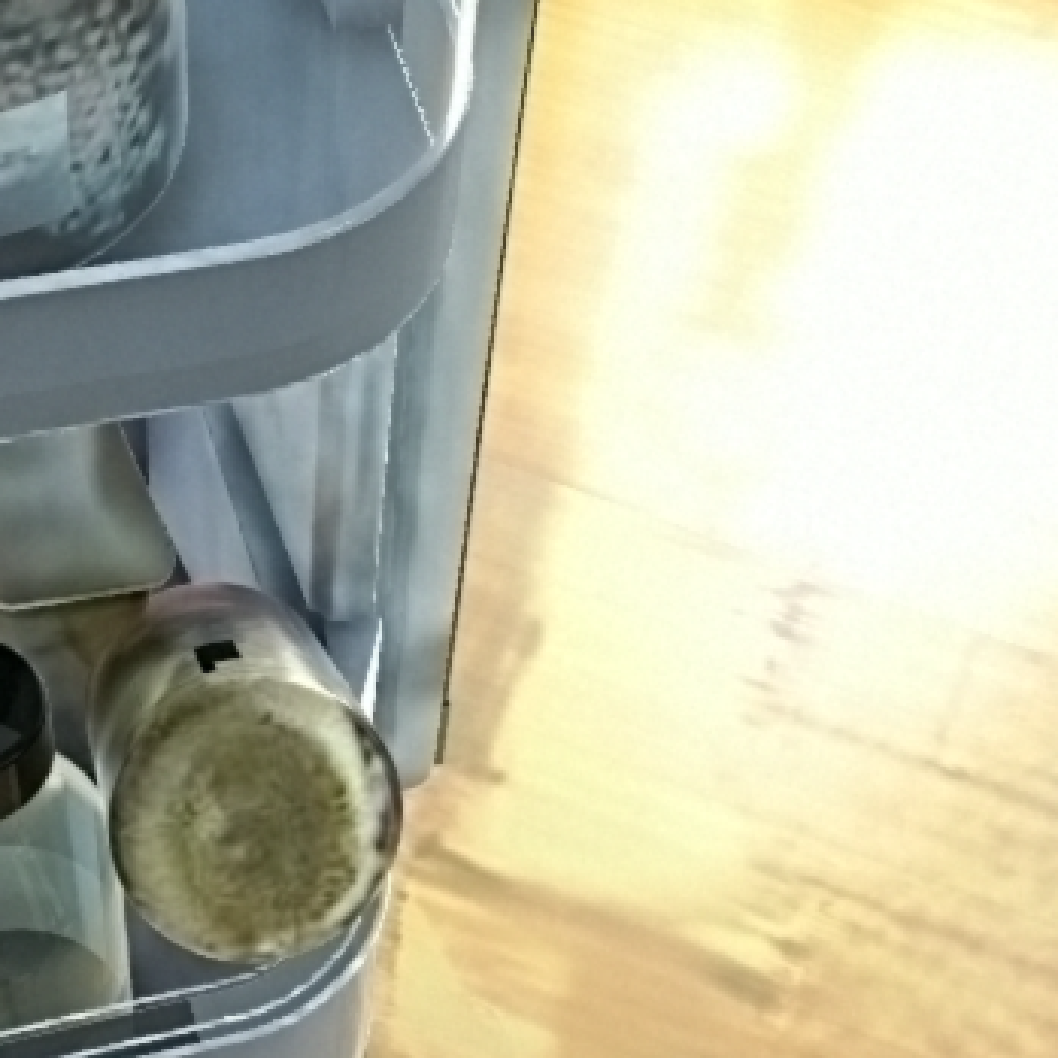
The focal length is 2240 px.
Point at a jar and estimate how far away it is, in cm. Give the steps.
Location: (210, 626)
Edge pixels: (85, 713), (311, 629)
Size in pixels = sqrt((311 - 85)^2 + (713 - 629)^2) = 241 px
True size: about 5.1 cm
Distance = focal length * true size / size in pixels = 2240 * 5.1 / 241 = 47.4 cm
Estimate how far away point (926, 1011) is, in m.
1.559
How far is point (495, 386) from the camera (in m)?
1.916
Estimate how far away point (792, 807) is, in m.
1.660
